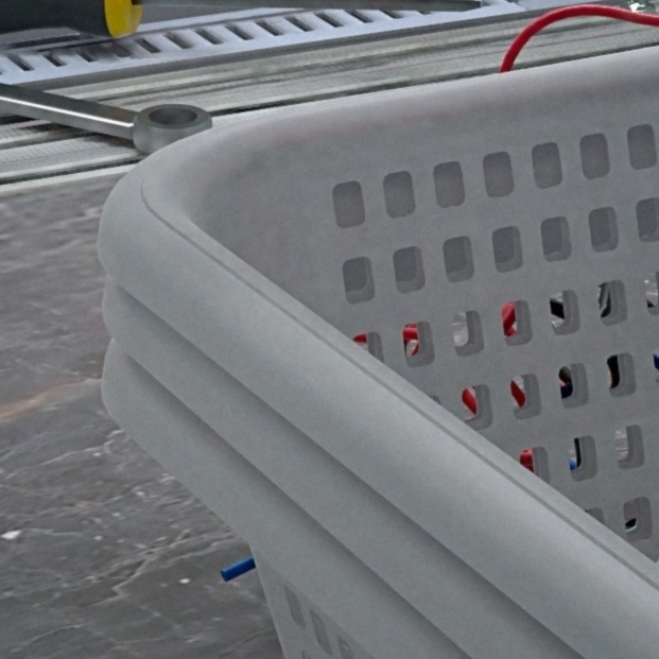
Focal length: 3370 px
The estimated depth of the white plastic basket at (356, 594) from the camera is 50.3 centimeters.
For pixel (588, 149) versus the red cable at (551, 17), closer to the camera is pixel (588, 149).
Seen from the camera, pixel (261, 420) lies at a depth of 52.6 centimeters.
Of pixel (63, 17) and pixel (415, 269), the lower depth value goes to pixel (415, 269).
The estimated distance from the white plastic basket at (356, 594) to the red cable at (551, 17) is 27.2 centimeters.
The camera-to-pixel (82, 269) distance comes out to 92.1 centimeters.
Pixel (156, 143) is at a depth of 100.7 centimeters.
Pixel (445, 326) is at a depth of 62.6 centimeters.
